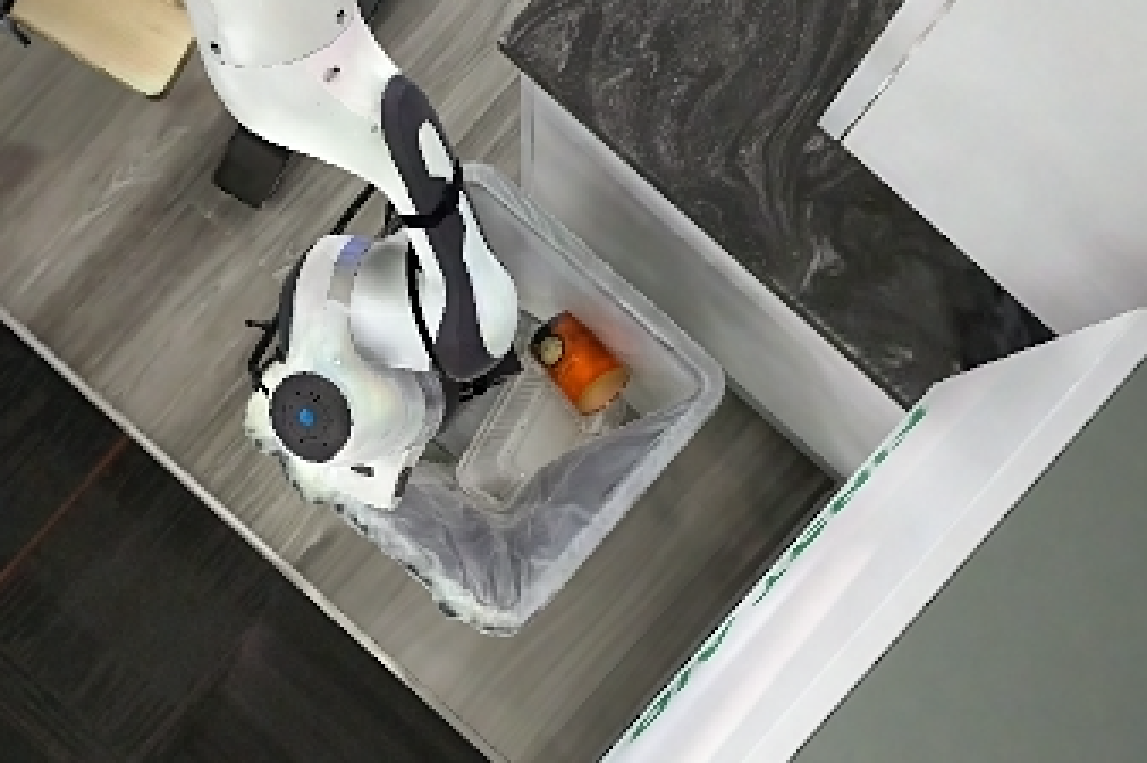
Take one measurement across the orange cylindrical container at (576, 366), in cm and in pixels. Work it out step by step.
Physical size ≈ 12.6 cm
Edge pixels: (544, 321), (611, 401)
Apparent size = √((611 − 544)² + (401 − 321)²) = 104 px
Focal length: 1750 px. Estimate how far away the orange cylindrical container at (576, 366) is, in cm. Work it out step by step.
Distance = focal length × physical size ÷ apparent size = 1750 × 12.6 ÷ 104 = 212.0 cm
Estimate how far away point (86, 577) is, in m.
2.507
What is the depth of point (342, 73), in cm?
116.1
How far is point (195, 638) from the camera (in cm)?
250.8
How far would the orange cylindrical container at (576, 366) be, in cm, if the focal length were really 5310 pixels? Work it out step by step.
Distance = focal length × physical size ÷ apparent size = 5310 × 12.6 ÷ 104 = 643.3 cm
